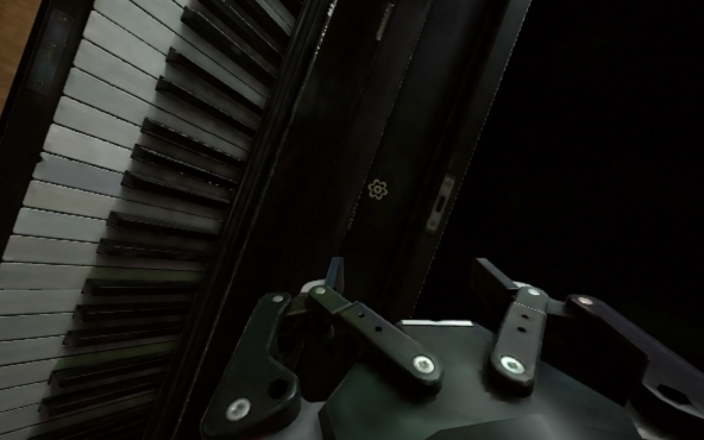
Can you estimate how far the white key located at <11, 326> is from point <504, 192>? I need it in centimetres. A rough figure will do.
Answer:
48 cm.
Taking 9 cm as the threshold, is point <25, 290> beyond it from the camera? Return a boolean.
Answer:
True
Using depth, how far is point <100, 363> from point <262, 199>? I need it in centimetres. A rough figure will do.
Answer:
25 cm.
Between point <262, 81> and point <113, 198>, which is at greater depth?
Answer:
Point <262, 81>.
If you measured from the camera, would the white key located at <11, 326> or point <100, 363> be closer?
Answer:
The white key located at <11, 326>.
Is the separation between point <504, 192> and the camera under 50 cm? Return a boolean.
Answer:
True
